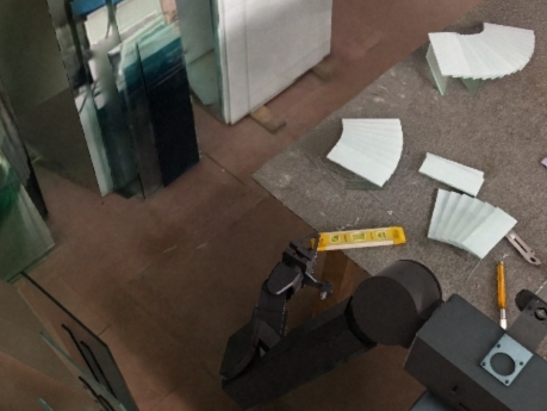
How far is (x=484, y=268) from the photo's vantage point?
6.772ft

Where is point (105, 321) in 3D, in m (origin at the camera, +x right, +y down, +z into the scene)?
(-0.516, 0.355, 2.736)

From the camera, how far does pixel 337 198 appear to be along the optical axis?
7.067ft

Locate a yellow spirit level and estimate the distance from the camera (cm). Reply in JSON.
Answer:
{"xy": [358, 240], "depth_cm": 206.4}

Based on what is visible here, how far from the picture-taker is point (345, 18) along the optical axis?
366.0 centimetres

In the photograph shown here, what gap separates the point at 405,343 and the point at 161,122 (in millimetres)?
1624

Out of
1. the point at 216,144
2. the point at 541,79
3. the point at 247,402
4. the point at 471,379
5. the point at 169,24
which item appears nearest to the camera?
the point at 471,379

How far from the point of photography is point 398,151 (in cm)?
222.3

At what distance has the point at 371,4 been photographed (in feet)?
12.232

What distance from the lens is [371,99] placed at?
2364 millimetres

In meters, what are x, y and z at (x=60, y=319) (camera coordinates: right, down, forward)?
(-0.445, 0.238, 1.859)

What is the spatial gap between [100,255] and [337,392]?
880 millimetres

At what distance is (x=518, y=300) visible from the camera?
1.386 meters

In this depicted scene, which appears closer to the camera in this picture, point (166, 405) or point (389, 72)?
point (389, 72)

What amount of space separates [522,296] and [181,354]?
58.96 inches

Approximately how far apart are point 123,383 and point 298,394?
0.880 metres

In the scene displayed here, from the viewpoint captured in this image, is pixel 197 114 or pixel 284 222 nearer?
pixel 284 222

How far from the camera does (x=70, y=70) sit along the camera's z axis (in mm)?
2645
